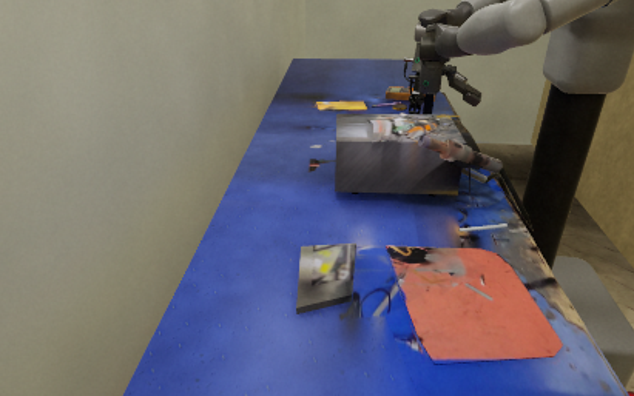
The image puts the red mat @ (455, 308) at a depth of 74 centimeters.
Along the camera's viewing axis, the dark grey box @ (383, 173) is 103 centimeters out.
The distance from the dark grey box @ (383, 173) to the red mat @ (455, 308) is 38 centimeters.
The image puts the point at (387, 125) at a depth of 105 centimeters.
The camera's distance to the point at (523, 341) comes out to 68 centimeters.
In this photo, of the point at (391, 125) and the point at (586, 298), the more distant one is the point at (586, 298).
